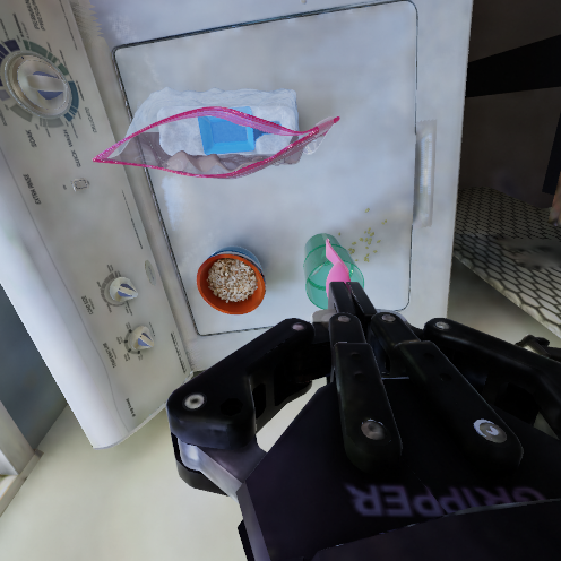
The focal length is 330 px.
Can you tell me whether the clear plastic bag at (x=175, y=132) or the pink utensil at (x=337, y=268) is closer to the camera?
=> pink utensil
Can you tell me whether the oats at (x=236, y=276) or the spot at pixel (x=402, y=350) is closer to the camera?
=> spot at pixel (x=402, y=350)
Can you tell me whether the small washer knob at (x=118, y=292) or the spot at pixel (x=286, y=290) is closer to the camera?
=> small washer knob at (x=118, y=292)
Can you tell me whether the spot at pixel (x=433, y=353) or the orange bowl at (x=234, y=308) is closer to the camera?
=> spot at pixel (x=433, y=353)
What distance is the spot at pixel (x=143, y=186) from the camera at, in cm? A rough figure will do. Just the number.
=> 55
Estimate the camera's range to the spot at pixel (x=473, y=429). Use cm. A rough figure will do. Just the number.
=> 7
